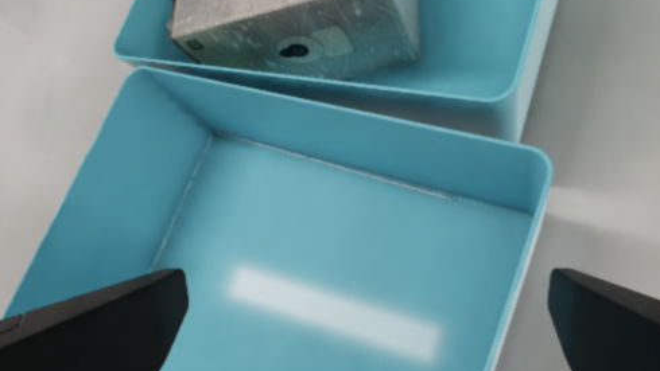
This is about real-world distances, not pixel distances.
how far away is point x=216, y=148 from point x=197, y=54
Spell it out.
nine centimetres
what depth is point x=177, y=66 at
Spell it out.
thirty-seven centimetres
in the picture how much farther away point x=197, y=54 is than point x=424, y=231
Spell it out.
six centimetres
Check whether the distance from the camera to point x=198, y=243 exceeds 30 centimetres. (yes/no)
yes
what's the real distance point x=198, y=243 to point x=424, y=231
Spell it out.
twenty centimetres
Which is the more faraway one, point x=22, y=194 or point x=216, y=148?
point x=22, y=194
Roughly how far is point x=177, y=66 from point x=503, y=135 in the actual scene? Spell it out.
twenty-four centimetres
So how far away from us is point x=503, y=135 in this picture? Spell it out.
twenty-nine centimetres
